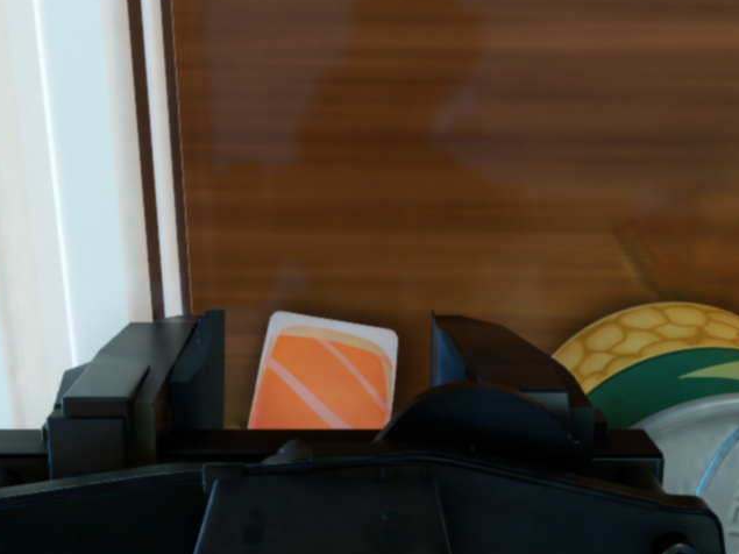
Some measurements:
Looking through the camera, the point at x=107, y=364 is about 6 inches away.
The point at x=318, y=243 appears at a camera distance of 8 inches.
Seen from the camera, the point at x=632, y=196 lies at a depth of 8 inches.
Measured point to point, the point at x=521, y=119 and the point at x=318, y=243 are 2 inches apart.
